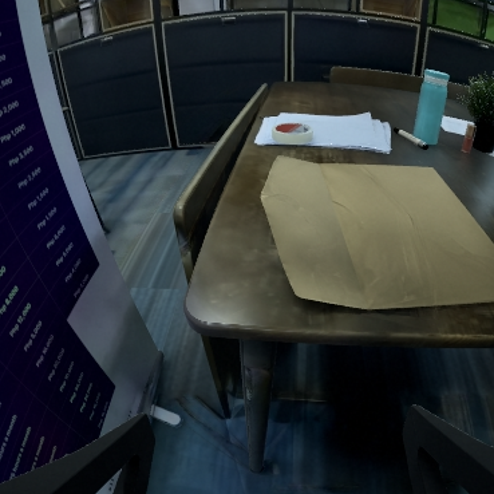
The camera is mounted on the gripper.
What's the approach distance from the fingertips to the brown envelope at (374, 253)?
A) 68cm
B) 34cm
B) 34cm
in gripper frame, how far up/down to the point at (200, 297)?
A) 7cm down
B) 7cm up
A) 7cm down
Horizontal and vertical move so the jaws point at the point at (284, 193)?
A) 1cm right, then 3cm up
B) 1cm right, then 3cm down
A) 1cm right, then 3cm up
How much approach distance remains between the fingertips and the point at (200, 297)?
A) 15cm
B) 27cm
B) 27cm
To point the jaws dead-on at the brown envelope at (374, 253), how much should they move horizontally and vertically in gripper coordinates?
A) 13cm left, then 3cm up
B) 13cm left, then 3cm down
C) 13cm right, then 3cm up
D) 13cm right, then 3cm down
D) 13cm right, then 3cm down
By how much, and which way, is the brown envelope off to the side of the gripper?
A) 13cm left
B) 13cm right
B) 13cm right
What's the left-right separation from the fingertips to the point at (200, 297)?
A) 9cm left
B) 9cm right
A) 9cm left
